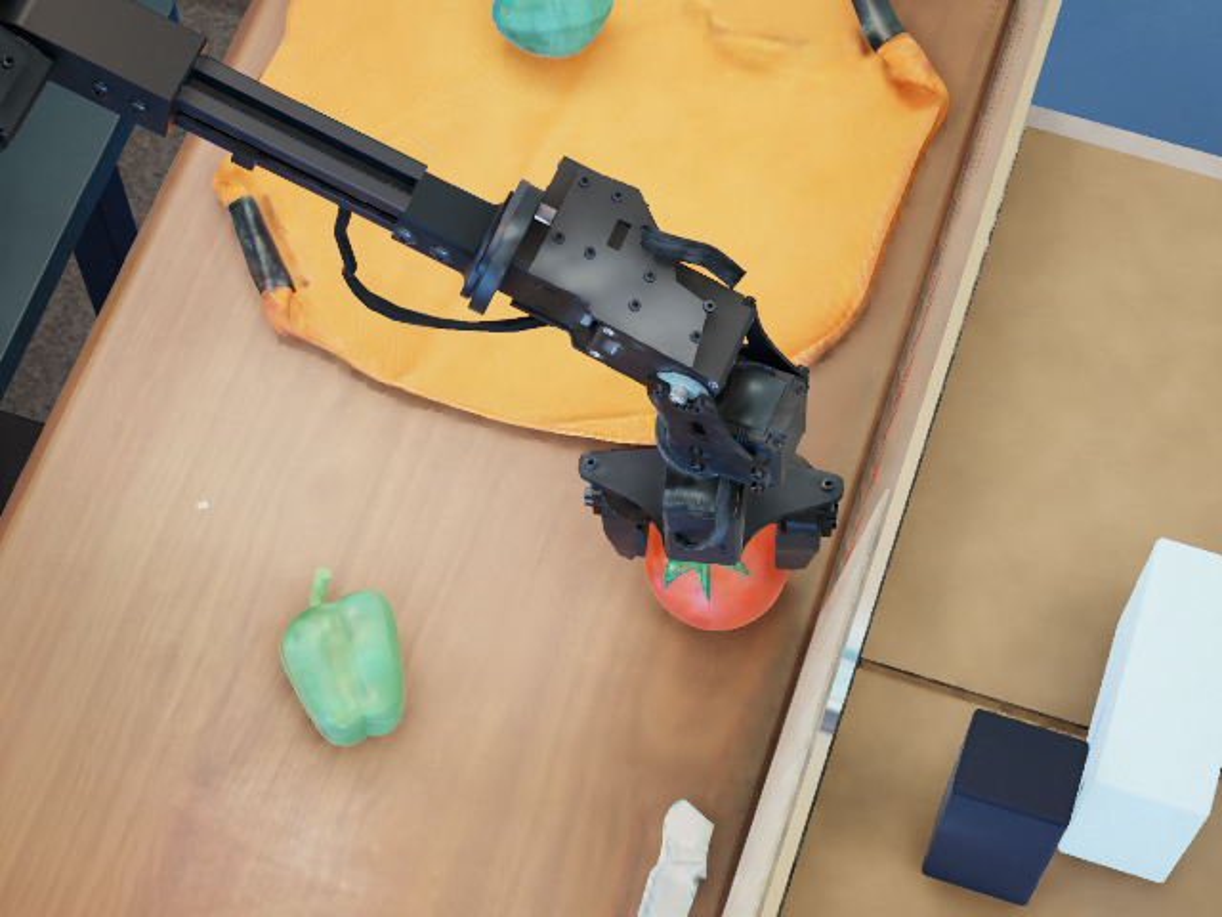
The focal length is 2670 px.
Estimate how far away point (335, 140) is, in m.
0.91
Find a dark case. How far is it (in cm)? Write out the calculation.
Pixel: (1030, 814)
Opposite edges: (945, 790), (1066, 827)
Apparent size = √((1066 − 945)² + (827 − 790)²) = 127 px
Physical size ≈ 4.2 cm
Depth = focal length × physical size ÷ apparent size = 2670 × 4.2 ÷ 127 = 88.3 cm
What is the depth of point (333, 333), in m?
1.17
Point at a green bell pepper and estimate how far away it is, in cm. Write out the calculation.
Pixel: (329, 639)
Opposite edges: (320, 567), (363, 739)
Apparent size = √((363 − 320)² + (739 − 567)²) = 177 px
Physical size ≈ 7.2 cm
Depth = focal length × physical size ÷ apparent size = 2670 × 7.2 ÷ 177 = 108.6 cm
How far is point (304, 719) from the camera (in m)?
1.09
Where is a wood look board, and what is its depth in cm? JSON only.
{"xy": [842, 602], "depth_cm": 99.6}
